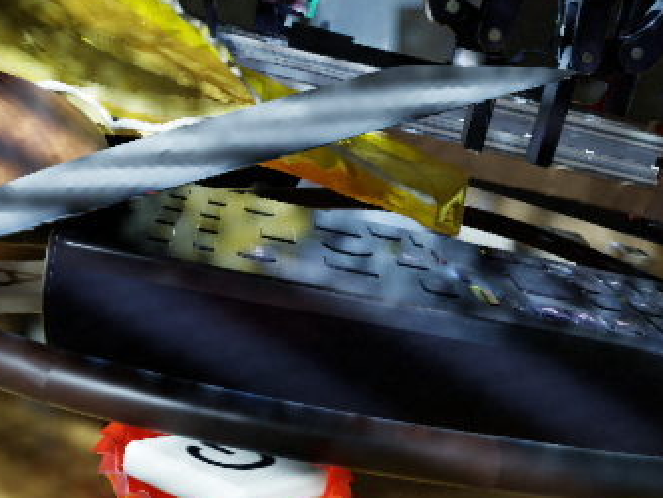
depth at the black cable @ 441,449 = 11 cm.
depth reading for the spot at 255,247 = 15 cm.
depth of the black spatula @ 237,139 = 15 cm.
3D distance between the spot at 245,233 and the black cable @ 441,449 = 6 cm.
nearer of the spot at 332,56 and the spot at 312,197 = The spot at 312,197.
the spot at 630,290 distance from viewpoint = 18 cm.
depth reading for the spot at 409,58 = 67 cm.
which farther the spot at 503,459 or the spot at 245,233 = The spot at 245,233.
